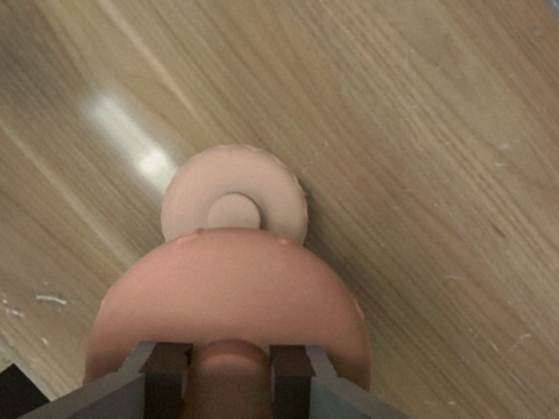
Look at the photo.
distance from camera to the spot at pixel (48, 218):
19.2 centimetres
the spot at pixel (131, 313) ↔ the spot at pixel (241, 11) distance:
20.8 centimetres
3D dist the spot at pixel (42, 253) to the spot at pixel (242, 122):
16.9 centimetres
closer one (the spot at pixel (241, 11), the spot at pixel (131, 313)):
the spot at pixel (131, 313)
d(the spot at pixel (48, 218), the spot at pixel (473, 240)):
30.7 centimetres
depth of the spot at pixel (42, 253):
19.3 centimetres
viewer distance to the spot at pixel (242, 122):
20.6 centimetres
